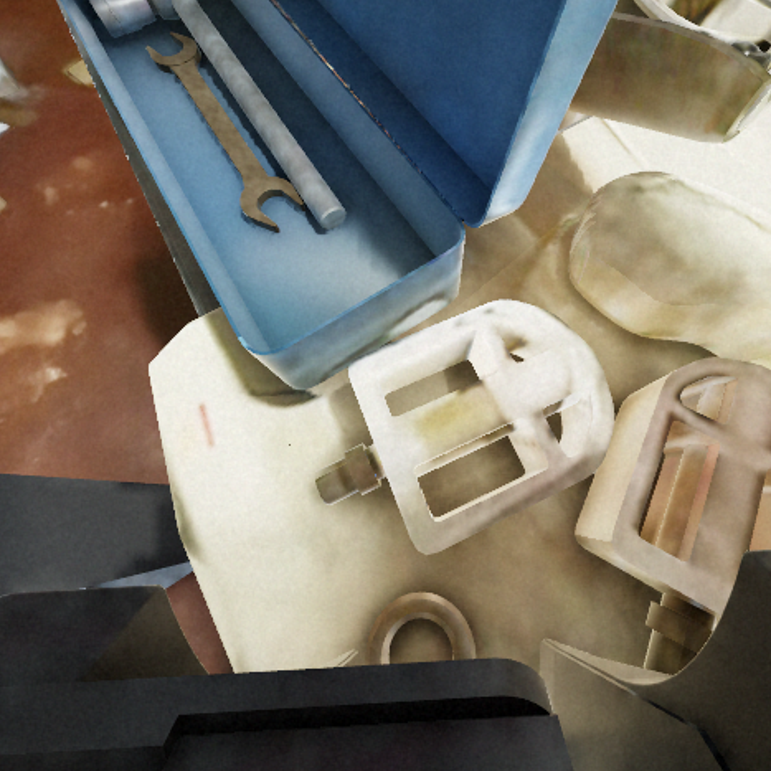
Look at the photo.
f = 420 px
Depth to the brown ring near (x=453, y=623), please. 14 centimeters.
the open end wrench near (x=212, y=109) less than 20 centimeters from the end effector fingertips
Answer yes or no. No.
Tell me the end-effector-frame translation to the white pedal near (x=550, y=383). Right: 3 centimeters, up: 8 centimeters, forward: 2 centimeters.
